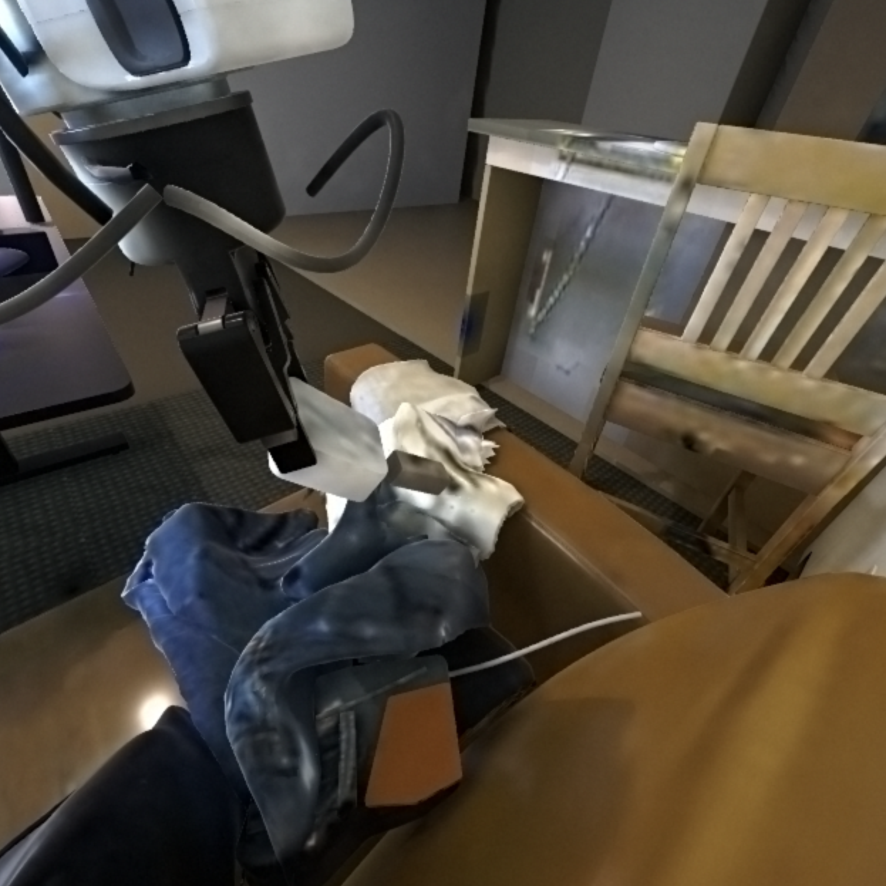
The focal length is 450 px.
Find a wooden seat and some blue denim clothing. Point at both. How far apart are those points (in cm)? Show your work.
Wooden seat: pixel (815, 431), depth ~ 80.1 cm
Blue denim clothing: pixel (256, 619), depth ~ 42.7 cm
Difference in the image plane ~ 87.0 cm
Depth difference = 80.1 - 42.7 = 37.4 cm
Distance = sqrt(difference in the image plane**2 + depth difference**2) = sqrt(87.0**2 + 37.4**2) = 94.7 cm
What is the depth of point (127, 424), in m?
1.566
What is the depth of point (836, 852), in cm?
14.9
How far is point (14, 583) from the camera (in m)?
1.066
